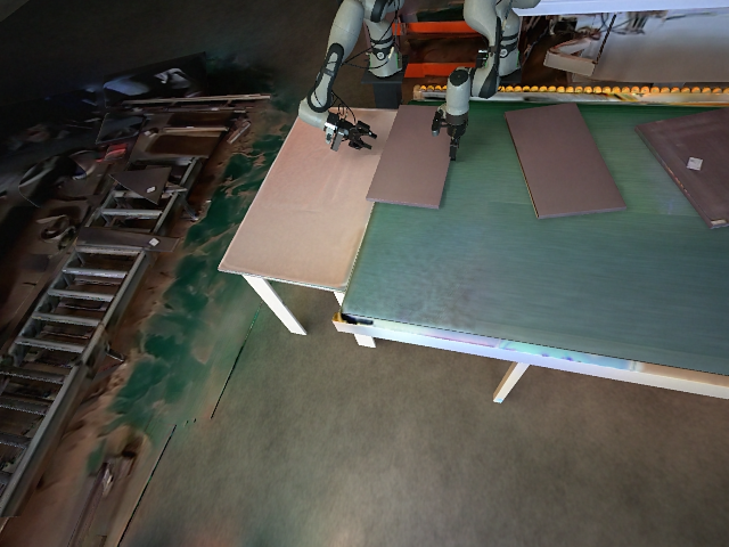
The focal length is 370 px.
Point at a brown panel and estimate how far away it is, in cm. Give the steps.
Location: (566, 184)
Endpoints: (522, 174), (598, 150)
Apparent span = √((598 − 522)² + (174 − 150)²) = 80 px
True span ≈ 32.1 cm
Distance = focal length × true span / apparent span = 370 × 32.1 / 80 = 148.5 cm
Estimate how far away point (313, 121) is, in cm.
161.4
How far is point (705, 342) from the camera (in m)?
1.075
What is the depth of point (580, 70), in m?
2.383
